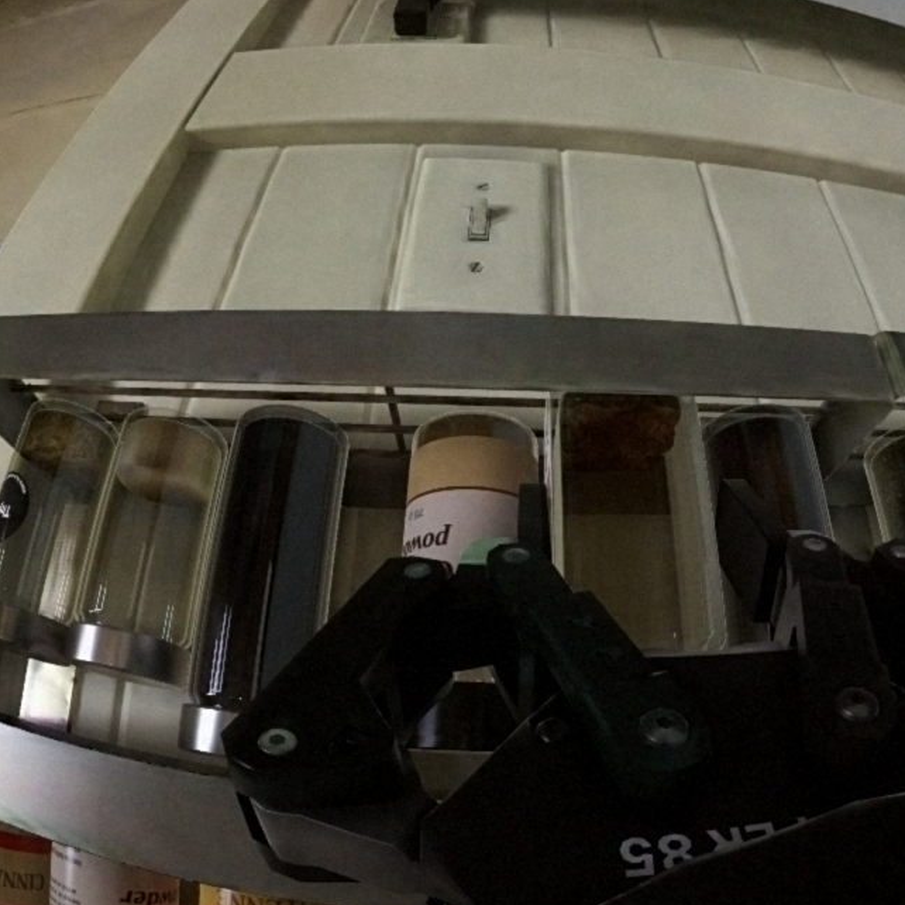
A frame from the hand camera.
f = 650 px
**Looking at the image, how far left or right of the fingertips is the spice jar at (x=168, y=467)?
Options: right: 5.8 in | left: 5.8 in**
left: 5.8 in

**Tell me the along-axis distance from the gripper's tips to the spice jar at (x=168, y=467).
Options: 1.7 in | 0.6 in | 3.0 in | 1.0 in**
1.0 in

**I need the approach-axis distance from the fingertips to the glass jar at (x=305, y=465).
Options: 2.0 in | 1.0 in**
1.0 in

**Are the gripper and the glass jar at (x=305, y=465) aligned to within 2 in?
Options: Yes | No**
No

